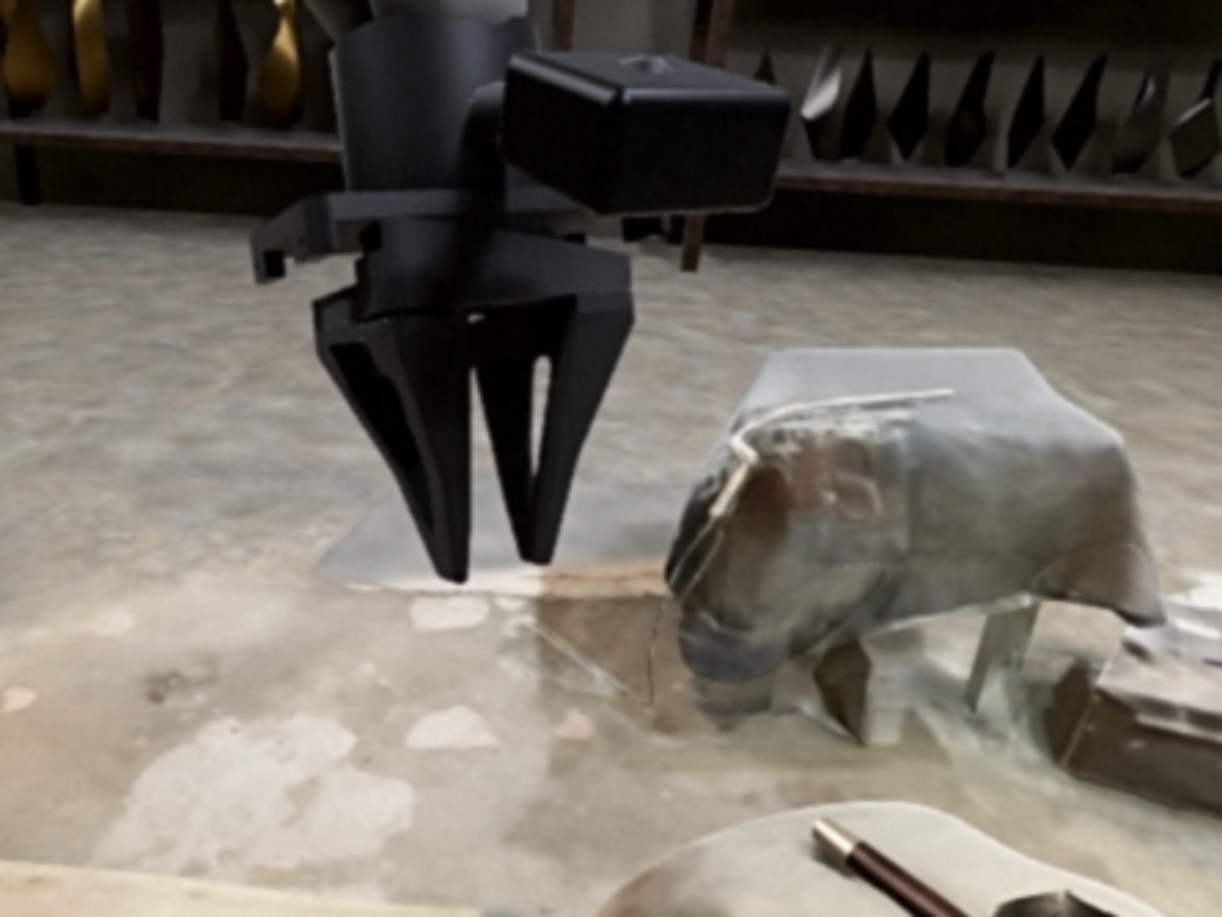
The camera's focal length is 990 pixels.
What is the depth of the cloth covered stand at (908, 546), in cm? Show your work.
Real span ≈ 34.5 cm
Edges: (670, 546), (1152, 546)
Span in the image = 1152 − 670 = 482 px
Depth = focal length × real span / span in the image = 990 × 34.5 / 482 = 70.9 cm
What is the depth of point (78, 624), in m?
0.929
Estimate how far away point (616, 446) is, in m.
1.399
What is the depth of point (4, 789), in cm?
72.8
